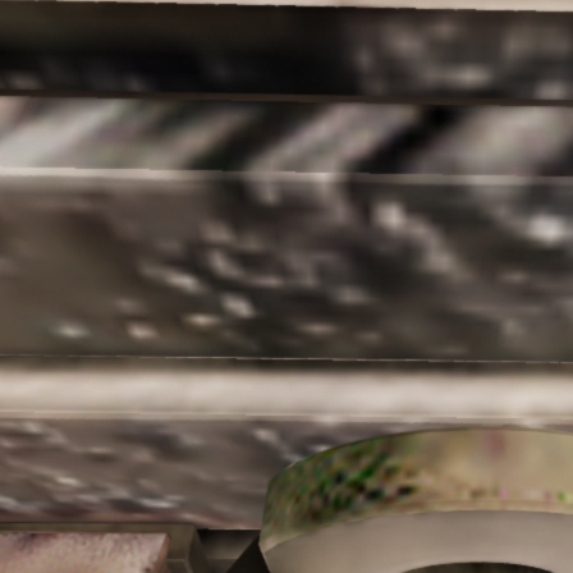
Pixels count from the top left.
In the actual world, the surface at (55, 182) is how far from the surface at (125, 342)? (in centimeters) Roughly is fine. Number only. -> 3
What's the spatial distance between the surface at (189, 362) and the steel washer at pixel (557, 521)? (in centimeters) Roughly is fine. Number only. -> 9
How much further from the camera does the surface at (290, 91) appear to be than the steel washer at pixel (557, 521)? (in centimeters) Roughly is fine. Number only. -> 4
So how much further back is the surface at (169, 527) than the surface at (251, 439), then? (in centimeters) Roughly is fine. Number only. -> 3
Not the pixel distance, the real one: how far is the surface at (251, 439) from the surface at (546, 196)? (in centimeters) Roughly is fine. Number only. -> 7
